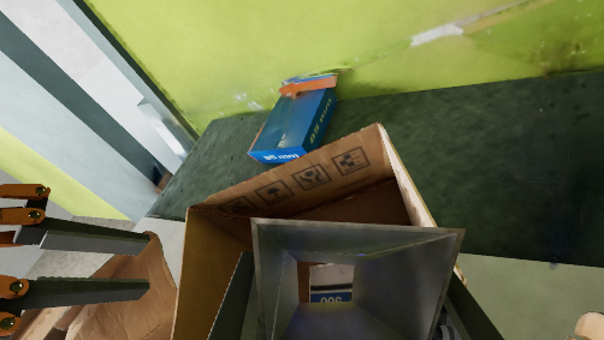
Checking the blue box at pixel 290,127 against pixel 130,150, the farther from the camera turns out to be pixel 130,150.
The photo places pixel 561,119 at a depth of 22.3 in.
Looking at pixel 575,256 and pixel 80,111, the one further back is pixel 80,111.
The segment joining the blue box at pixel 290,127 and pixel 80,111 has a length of 42.6 in.
